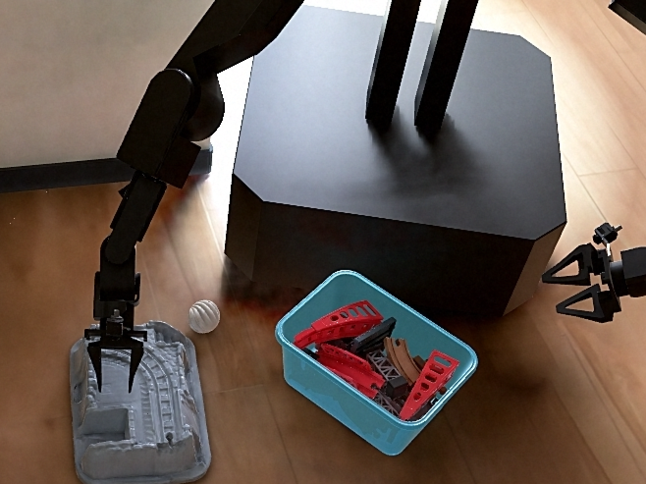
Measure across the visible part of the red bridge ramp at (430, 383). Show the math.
Actual span ≈ 11.0 cm
Opposite edges: (416, 411), (446, 355)
Span in the image = √((446 − 416)² + (411 − 355)²) = 64 px
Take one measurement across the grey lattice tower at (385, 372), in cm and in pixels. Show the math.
Actual span ≈ 10.2 cm
Opposite edges: (370, 347), (400, 395)
Span in the image = √((400 − 370)² + (395 − 347)²) = 57 px
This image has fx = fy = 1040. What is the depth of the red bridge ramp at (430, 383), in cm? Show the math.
Depth = focal length × actual span / span in the image = 1040 × 11.0 / 64 = 178.8 cm
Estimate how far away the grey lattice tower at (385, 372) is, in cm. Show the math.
Depth = focal length × actual span / span in the image = 1040 × 10.2 / 57 = 186.1 cm
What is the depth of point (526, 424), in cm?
189.2
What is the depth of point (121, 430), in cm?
178.3
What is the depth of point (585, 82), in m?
2.514
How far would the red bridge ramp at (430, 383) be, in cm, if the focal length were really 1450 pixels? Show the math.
Depth = focal length × actual span / span in the image = 1450 × 11.0 / 64 = 249.2 cm
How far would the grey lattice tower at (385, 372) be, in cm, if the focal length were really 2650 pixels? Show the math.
Depth = focal length × actual span / span in the image = 2650 × 10.2 / 57 = 474.2 cm
